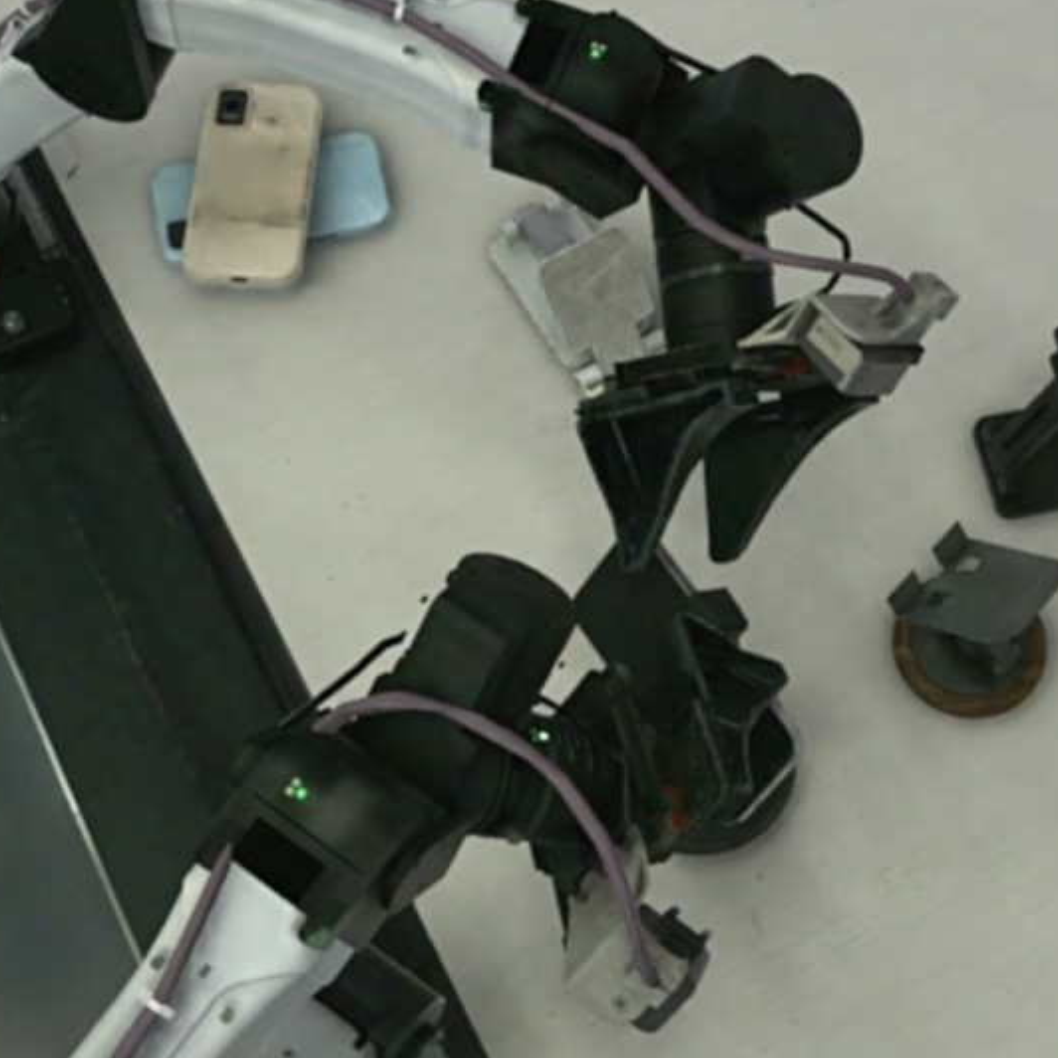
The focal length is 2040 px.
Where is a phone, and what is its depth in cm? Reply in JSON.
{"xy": [239, 156], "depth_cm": 134.4}
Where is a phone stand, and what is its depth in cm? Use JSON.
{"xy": [939, 641], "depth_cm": 125.4}
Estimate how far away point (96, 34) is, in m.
0.976
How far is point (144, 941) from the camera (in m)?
1.164
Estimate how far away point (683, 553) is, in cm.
128.1
